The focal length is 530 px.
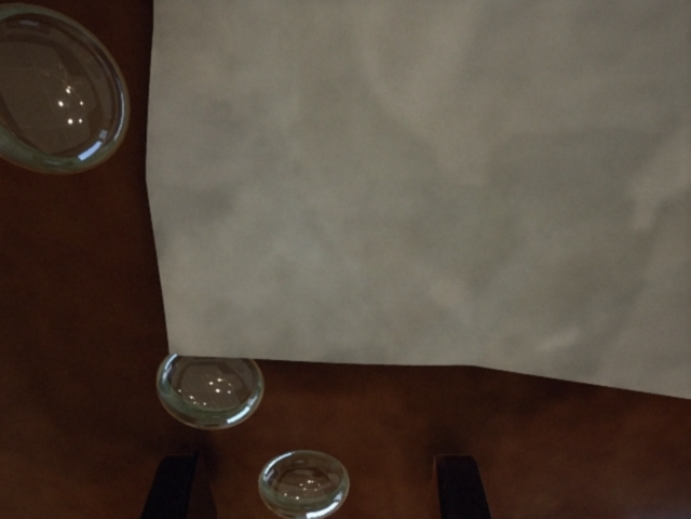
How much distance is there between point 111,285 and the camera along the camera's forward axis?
8.3 cm

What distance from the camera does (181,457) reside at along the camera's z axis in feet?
0.305

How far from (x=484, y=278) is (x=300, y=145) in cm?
3.4

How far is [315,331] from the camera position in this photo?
81mm

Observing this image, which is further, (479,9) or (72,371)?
(72,371)

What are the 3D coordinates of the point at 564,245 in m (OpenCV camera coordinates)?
(0.032, -0.002, 0.077)

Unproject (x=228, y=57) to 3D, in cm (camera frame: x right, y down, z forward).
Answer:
(-1.3, -2.3, 6.1)

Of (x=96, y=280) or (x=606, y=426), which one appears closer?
(x=96, y=280)

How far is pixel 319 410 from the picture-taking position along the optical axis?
0.099m

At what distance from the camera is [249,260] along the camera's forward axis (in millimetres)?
73

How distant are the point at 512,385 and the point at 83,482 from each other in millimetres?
88

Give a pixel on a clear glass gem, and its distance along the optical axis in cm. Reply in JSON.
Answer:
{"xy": [299, 477], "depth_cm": 9.9}

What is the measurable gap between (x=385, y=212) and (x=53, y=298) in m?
0.054

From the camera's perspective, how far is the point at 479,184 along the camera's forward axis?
72 millimetres

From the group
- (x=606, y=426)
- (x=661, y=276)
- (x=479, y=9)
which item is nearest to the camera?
(x=479, y=9)

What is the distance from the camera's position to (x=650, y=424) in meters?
0.103

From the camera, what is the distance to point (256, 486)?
111mm

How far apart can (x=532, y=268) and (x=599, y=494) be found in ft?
0.219
